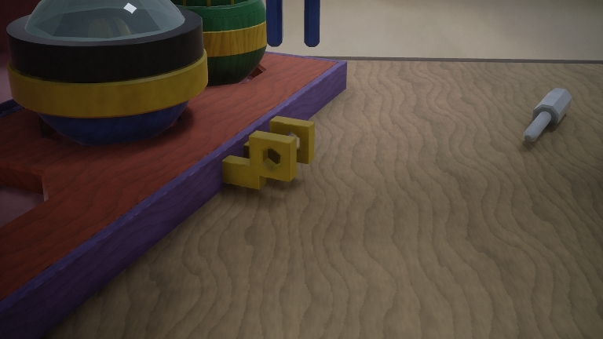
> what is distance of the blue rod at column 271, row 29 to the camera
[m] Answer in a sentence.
The distance between the lens and the blue rod at column 271, row 29 is 0.149 m.
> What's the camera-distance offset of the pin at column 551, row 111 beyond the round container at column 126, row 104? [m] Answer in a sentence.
The additional distance from the camera to the pin at column 551, row 111, beyond the round container at column 126, row 104, is 0.074 m.
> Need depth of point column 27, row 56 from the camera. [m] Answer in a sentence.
In this image, the depth of point column 27, row 56 is roughly 0.256 m.
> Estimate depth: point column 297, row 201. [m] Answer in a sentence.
Measured from the camera, point column 297, row 201 is 0.266 m away.
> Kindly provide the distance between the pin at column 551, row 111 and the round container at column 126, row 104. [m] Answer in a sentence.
From the pin at column 551, row 111 to the round container at column 126, row 104 it is 0.199 m.
